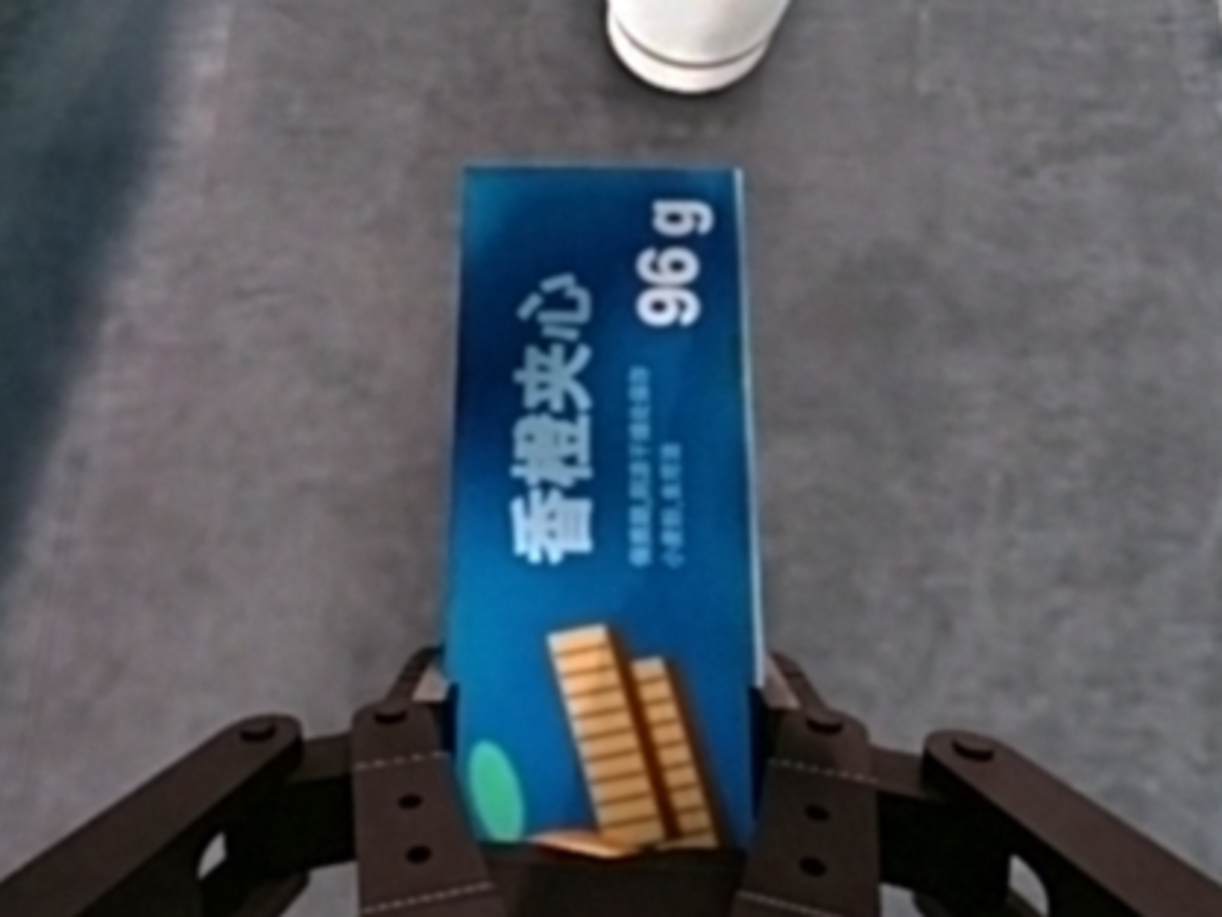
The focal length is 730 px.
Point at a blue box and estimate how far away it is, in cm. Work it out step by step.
Pixel: (564, 358)
Opposite edges: (451, 511), (755, 511)
Apparent size = 755 − 451 = 304 px
Real size ≈ 5.3 cm
Depth = focal length × real size ÷ apparent size = 730 × 5.3 ÷ 304 = 12.7 cm
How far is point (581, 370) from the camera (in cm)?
13.3
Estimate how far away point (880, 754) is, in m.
0.109
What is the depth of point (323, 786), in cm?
10.4
